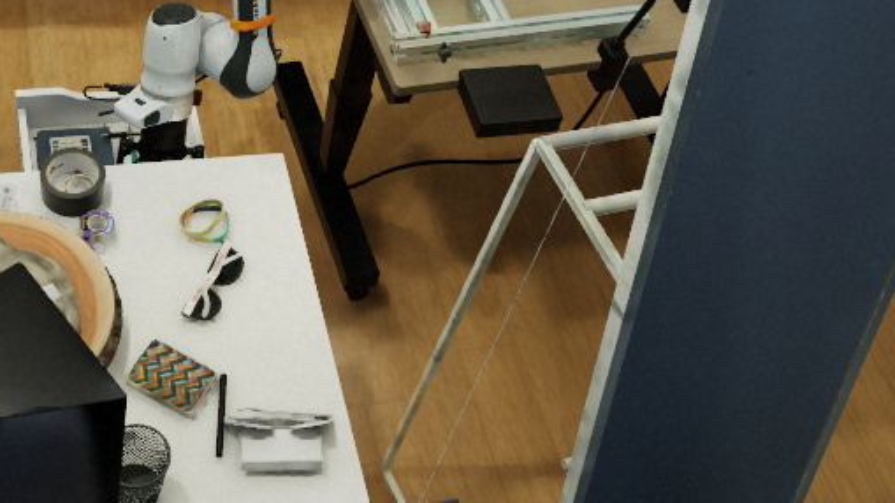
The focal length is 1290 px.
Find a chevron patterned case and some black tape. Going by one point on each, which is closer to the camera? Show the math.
Chevron patterned case: pixel (183, 377), depth ~ 178.1 cm
Black tape: pixel (92, 169), depth ~ 197.6 cm
Comparison: 178.1 < 197.6
Answer: chevron patterned case
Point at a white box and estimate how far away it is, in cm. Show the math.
Position in the image: (303, 442)
Edges: (239, 450), (321, 450)
Size in pixels = 321 - 239 = 82 px
Actual size ~ 11.0 cm
Depth = focal length * actual size / size in pixels = 1290 * 11.0 / 82 = 173.0 cm
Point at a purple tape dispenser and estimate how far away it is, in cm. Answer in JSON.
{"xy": [104, 233], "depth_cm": 190.5}
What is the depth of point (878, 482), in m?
2.74
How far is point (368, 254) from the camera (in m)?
2.73
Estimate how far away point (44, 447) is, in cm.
132.2
